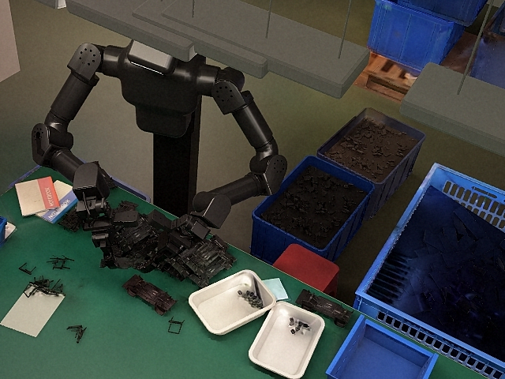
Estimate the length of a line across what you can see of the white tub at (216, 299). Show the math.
Physical size ≈ 17.9 cm
Edges: (221, 279), (244, 324)
Size in the image = √((244 - 221)² + (324 - 279)²) = 51 px
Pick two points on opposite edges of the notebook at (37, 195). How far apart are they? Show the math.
Physical size ≈ 14.1 cm
Edges: (19, 200), (55, 191)
Size in the image = √((55 - 19)² + (200 - 191)²) = 37 px
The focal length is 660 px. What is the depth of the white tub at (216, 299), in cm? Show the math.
Depth = focal length · physical size / size in the image = 660 · 17.9 / 51 = 231.6 cm
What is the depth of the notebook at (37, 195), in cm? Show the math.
Depth = focal length · physical size / size in the image = 660 · 14.1 / 37 = 251.5 cm
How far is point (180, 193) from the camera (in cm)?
266.0
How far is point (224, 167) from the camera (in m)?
3.952
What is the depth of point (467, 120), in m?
1.040
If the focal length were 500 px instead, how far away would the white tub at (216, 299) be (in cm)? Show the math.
Depth = focal length · physical size / size in the image = 500 · 17.9 / 51 = 175.5 cm
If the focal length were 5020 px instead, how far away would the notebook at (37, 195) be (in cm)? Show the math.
Depth = focal length · physical size / size in the image = 5020 · 14.1 / 37 = 1913.0 cm
